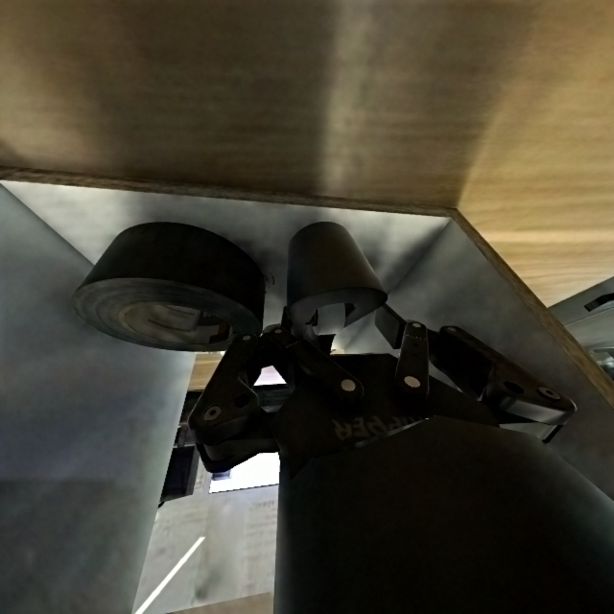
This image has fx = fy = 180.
The camera sees the black tape dispenser at pixel x=316, y=282 at a depth of 0.10 m.
Looking through the camera, the black tape roll at pixel x=199, y=303 is about 0.12 m away.
The spot at pixel x=21, y=127 lies at roughly 0.10 m from the camera.
Of the spot at pixel x=466, y=282 and the spot at pixel x=200, y=82, the more distant from the viewpoint is the spot at pixel x=466, y=282.
When the spot at pixel x=445, y=298 and the spot at pixel x=181, y=123 are compared by distance to the camera, the closer is the spot at pixel x=181, y=123.
In camera coordinates, the spot at pixel x=356, y=260 has a depth of 0.11 m.
